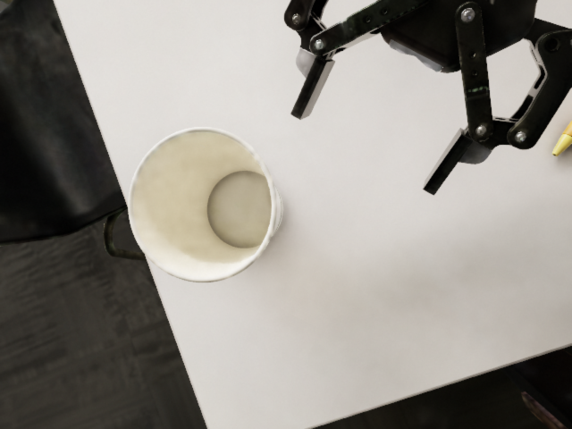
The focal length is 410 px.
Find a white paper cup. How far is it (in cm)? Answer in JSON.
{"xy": [180, 187], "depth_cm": 28.8}
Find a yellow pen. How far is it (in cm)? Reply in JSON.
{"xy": [567, 138], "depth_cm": 29.7}
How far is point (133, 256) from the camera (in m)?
0.77
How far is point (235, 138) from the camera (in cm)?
23.1
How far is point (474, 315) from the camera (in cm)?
31.4
